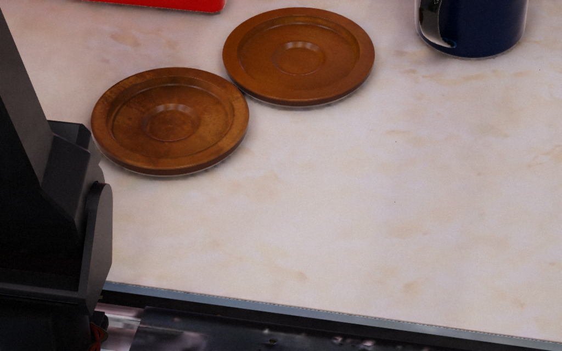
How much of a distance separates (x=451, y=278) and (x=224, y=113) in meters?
0.221

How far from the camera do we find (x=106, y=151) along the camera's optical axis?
3.962 ft

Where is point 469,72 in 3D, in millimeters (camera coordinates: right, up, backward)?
(139, 76, -1286)

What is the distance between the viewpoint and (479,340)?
1.098 metres

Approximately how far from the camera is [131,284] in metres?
1.130

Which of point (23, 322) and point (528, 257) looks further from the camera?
point (528, 257)

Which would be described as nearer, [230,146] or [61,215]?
[61,215]

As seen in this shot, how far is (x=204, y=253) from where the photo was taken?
1.149 metres

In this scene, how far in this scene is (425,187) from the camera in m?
1.193

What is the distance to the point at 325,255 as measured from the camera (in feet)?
3.755

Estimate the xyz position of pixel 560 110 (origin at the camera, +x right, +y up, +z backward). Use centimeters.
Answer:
(20.1, 4.7, -125.1)

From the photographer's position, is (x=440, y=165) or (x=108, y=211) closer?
(x=108, y=211)

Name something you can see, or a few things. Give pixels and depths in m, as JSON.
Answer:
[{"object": "brown saucer", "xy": [290, 42], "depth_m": 1.307}]

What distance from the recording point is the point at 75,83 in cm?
128.5

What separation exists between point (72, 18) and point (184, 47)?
9.7cm

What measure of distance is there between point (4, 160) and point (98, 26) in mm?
420

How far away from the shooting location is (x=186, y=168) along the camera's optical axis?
3.921 ft

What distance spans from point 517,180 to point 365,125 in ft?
0.388
